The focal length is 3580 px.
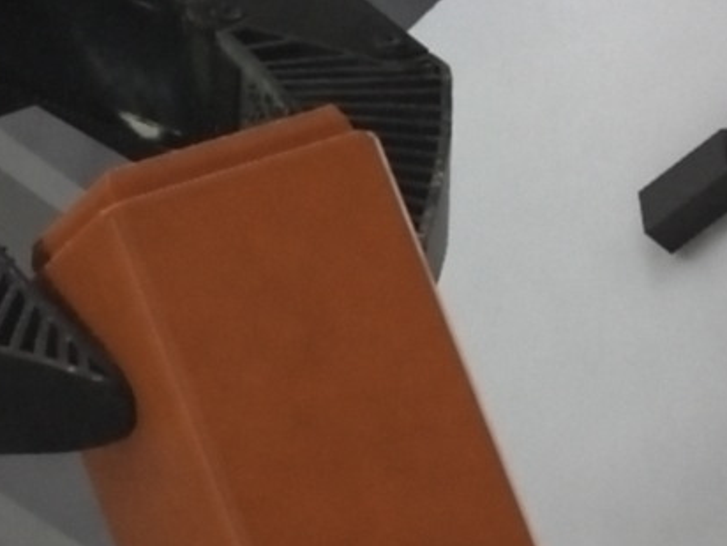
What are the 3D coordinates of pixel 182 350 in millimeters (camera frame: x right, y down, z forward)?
(-23, 10, 456)

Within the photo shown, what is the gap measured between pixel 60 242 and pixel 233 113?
56mm

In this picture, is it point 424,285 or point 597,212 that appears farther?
point 597,212

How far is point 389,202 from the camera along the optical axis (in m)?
0.47

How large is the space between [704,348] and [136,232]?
0.983 ft

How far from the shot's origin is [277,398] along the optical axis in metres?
0.46

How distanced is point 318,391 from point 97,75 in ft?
0.37

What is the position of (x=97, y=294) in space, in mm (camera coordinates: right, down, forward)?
(-35, 3, 467)

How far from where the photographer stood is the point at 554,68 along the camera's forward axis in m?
0.85

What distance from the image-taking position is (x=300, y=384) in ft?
1.51

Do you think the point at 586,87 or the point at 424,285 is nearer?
the point at 424,285

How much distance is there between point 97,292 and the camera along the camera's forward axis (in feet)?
1.53

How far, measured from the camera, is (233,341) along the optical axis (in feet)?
1.51

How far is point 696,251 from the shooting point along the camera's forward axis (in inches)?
30.00

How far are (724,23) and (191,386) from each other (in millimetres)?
369

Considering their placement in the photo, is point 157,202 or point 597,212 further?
point 597,212

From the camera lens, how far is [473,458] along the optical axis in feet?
1.53
